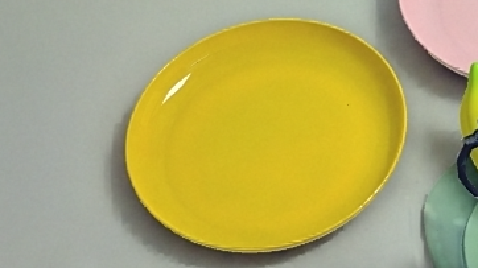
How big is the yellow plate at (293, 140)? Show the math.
Physical size ≈ 19.7 cm
Opposite edges: (126, 135), (405, 135)
Apparent size = 405 − 126 = 279 px
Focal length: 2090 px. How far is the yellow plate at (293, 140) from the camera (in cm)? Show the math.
Distance = focal length × physical size / apparent size = 2090 × 19.7 / 279 = 147.6 cm
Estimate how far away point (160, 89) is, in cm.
148.7
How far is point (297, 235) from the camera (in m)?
1.412
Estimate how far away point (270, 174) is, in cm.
144.5
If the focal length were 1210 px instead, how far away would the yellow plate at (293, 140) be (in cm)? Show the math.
Distance = focal length × physical size / apparent size = 1210 × 19.7 / 279 = 85.4 cm
